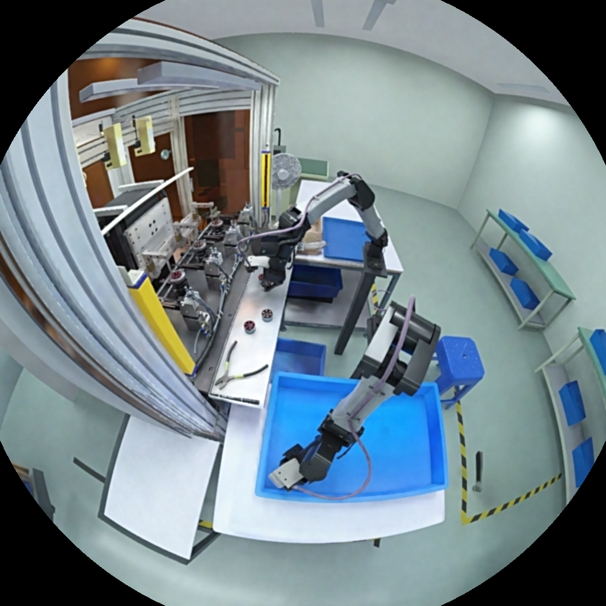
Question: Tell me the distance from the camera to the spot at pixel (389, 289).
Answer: 132.8 cm

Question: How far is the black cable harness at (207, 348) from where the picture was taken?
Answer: 60.0 cm

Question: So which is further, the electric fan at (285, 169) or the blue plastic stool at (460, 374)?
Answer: the electric fan

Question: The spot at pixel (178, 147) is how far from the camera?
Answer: 81.8 cm

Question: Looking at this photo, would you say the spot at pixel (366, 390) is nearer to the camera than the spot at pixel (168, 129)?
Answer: yep

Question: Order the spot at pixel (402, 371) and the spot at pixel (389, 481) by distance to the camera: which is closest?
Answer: the spot at pixel (402, 371)

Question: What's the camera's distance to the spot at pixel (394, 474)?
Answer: 52.9 cm

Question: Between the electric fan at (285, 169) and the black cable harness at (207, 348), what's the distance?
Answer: 132.9 cm

